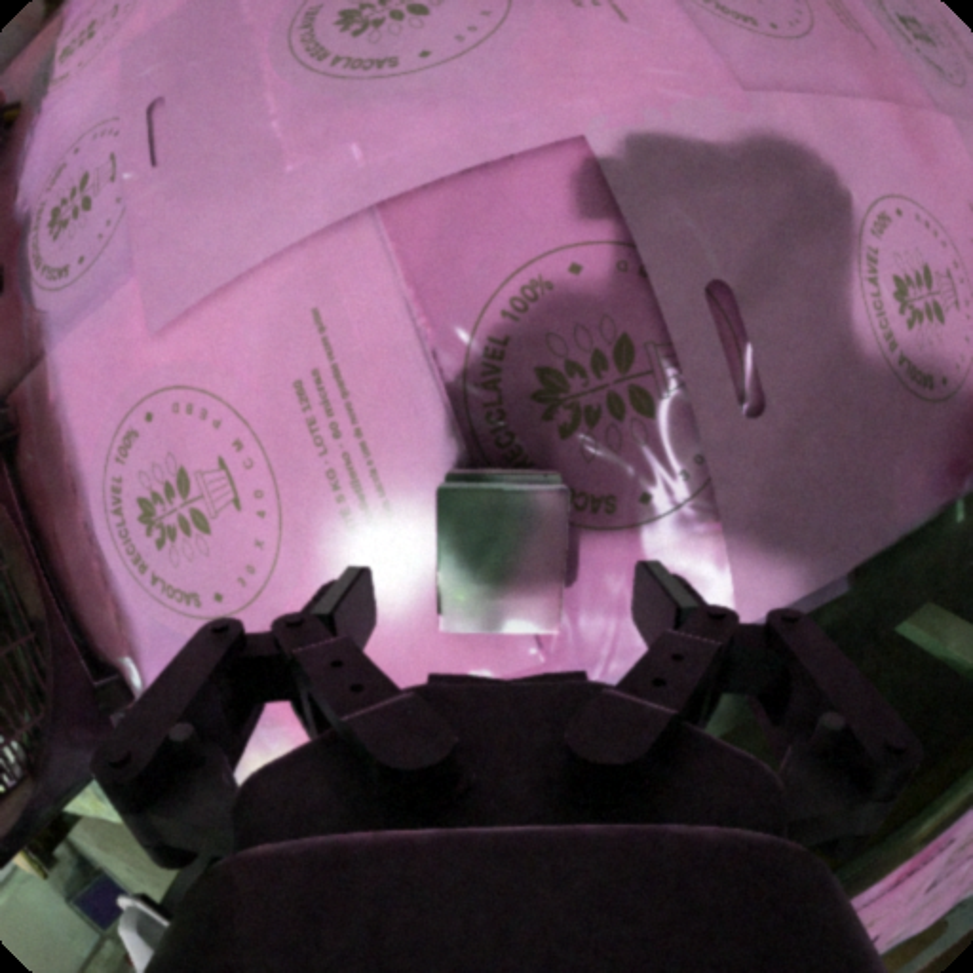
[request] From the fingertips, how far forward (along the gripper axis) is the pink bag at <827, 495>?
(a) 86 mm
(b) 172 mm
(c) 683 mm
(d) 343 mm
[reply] a
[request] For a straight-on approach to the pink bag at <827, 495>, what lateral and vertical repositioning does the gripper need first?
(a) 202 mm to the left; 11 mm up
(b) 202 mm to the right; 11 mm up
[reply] b
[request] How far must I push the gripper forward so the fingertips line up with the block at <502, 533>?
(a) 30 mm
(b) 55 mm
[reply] b
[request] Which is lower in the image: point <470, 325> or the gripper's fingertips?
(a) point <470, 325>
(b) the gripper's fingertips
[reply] b
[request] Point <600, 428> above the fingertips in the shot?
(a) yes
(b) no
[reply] a
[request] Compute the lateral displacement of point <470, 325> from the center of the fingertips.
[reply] 16 mm to the left
